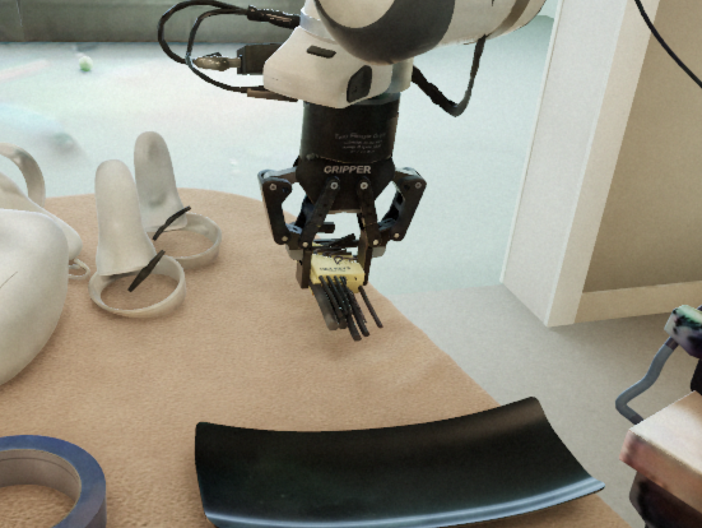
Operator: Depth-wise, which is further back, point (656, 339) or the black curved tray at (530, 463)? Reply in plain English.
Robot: Point (656, 339) sits farther back.
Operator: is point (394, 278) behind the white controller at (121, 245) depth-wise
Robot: yep
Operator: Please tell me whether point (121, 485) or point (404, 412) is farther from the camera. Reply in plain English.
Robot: That's point (404, 412).
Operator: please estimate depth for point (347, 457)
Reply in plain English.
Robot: I'd say 601 mm.
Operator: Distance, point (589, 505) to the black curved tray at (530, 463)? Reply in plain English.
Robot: Somewhere around 48 mm.
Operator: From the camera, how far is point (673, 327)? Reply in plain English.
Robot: Roughly 675 mm from the viewpoint.
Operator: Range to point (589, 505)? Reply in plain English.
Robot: It's about 599 mm away.
